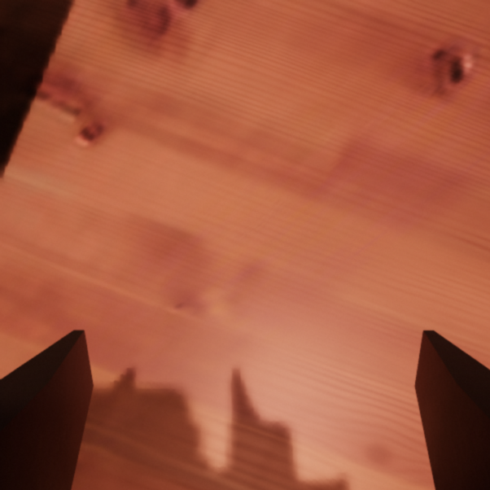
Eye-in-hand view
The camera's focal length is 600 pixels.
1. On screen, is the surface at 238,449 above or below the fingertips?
Below
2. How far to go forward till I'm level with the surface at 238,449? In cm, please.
17.7 cm
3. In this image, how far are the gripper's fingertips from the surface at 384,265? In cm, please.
28.8 cm
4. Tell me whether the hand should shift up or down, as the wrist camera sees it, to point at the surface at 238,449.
Down
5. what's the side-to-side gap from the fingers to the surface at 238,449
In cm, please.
Left: 1.2 cm
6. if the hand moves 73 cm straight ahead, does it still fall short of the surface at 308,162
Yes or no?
No
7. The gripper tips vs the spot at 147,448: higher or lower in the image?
Higher
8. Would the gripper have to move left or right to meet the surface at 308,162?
Right
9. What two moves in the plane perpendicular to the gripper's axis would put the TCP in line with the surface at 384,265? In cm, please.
Right: 7.7 cm, down: 11.7 cm
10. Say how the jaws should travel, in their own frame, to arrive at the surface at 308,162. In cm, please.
Right: 3.1 cm, down: 6.5 cm, forward: 29.4 cm
